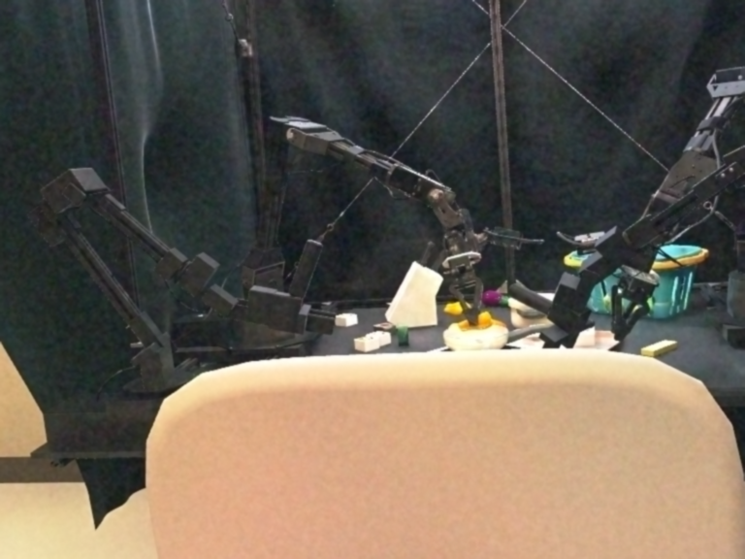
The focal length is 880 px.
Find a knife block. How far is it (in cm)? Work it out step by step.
Pixel: (416, 297)
Edges: (397, 290), (436, 311)
Apparent size = sqrt((436 - 397)^2 + (311 - 290)^2) = 44 px
True size: about 10.0 cm
Depth = focal length * true size / apparent size = 880 * 10.0 / 44 = 200.0 cm
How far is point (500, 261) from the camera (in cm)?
209.7
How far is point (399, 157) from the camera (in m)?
2.097
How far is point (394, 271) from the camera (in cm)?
214.7
